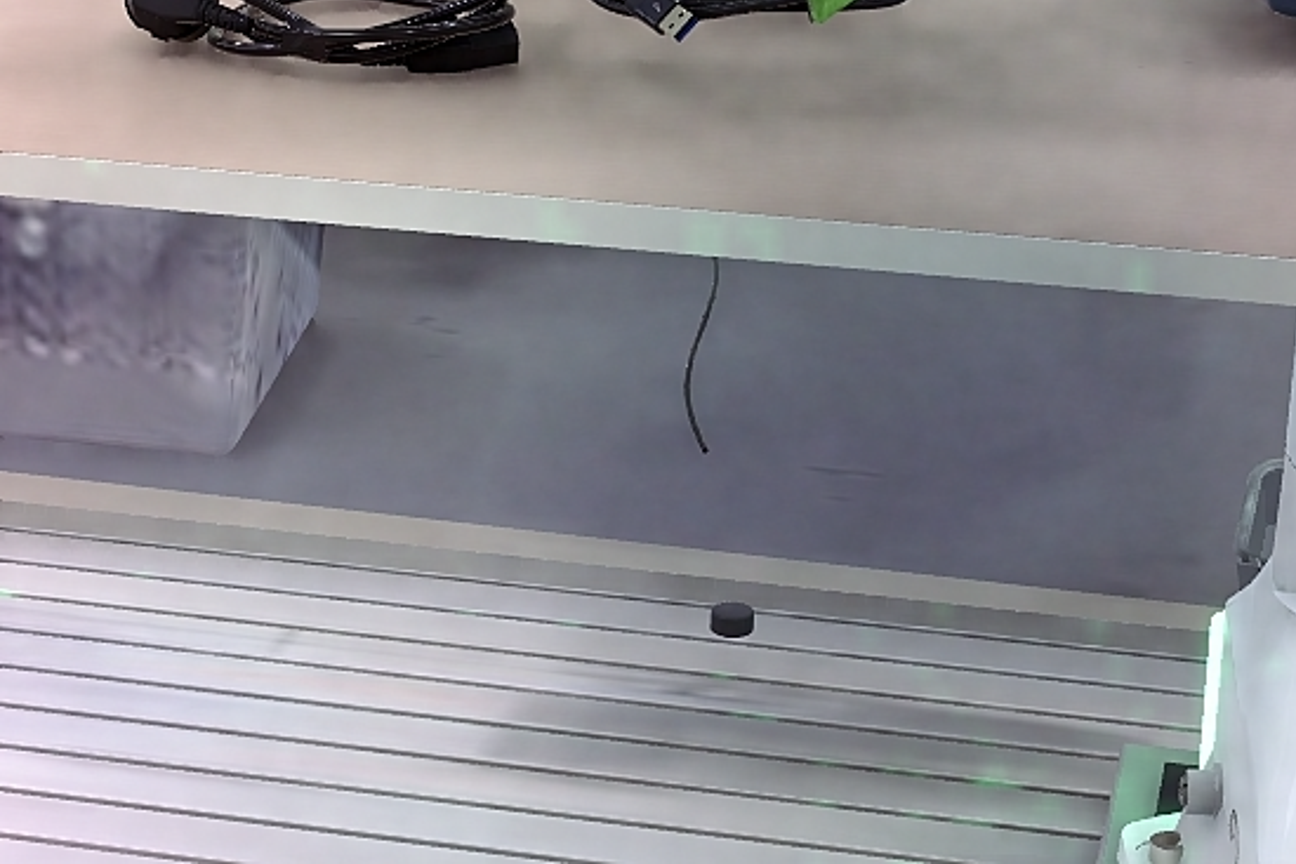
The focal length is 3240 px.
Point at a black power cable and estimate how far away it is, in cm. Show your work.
Position in the image: (474, 41)
Edges: (125, 4), (515, 15)
Size in the image = sqrt((515 - 125)^2 + (15 - 4)^2) = 390 px
Real size: about 17.0 cm
Distance from the camera = focal length * real size / size in the image = 3240 * 17.0 / 390 = 141.2 cm
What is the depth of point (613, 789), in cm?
108.4
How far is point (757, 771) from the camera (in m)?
1.101
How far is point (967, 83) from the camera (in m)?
1.404
